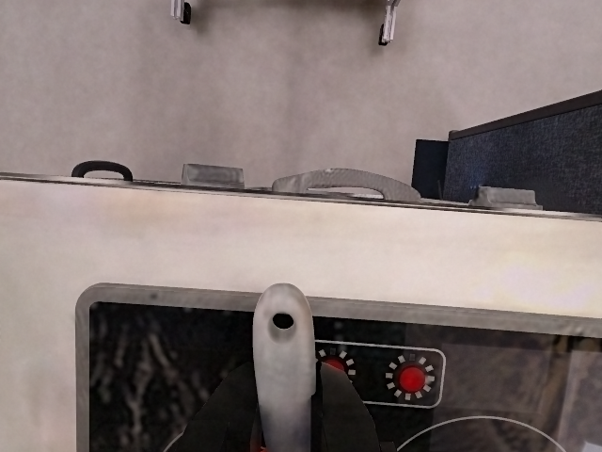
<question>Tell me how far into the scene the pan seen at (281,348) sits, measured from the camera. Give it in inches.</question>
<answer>The camera is 4.2 in from the pan seen at (281,348).</answer>
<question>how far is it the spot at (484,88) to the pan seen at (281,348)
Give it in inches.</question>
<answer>I get 35.0 in.</answer>
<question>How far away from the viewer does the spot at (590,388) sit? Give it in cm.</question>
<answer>Close to 16.5 cm.</answer>
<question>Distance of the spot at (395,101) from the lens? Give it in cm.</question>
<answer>Somewhere near 81.0 cm.</answer>
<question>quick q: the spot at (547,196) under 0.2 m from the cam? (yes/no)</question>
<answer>no</answer>
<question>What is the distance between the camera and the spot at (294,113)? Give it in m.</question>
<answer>Estimated at 0.816 m.</answer>
